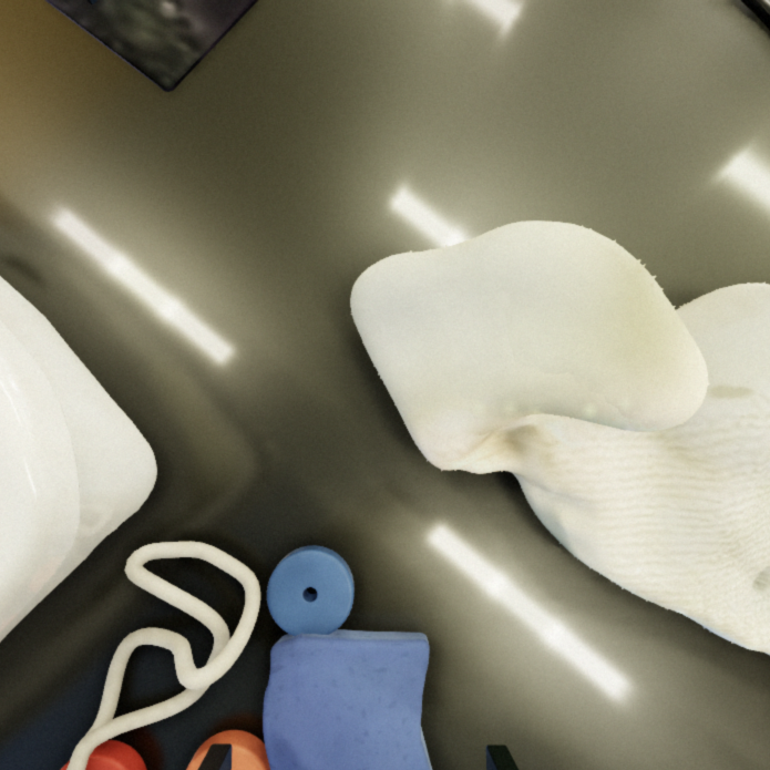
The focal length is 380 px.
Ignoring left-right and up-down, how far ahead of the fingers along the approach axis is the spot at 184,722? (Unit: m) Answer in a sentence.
The forward offset of the spot at 184,722 from the gripper's fingertips along the gripper's pointing direction is 0.026 m.
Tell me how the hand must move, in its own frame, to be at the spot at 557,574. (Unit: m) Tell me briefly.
It's 0.090 m right, 0.054 m up and 0.028 m forward.
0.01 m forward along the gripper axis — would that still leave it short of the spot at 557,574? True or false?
true
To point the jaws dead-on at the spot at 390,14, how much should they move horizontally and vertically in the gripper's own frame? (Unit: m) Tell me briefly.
Shift 0.016 m right and 0.338 m up.
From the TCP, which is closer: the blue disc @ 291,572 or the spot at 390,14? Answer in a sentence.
The fingertips lie closer to one of the blue disc @ 291,572 and the spot at 390,14: the blue disc @ 291,572.
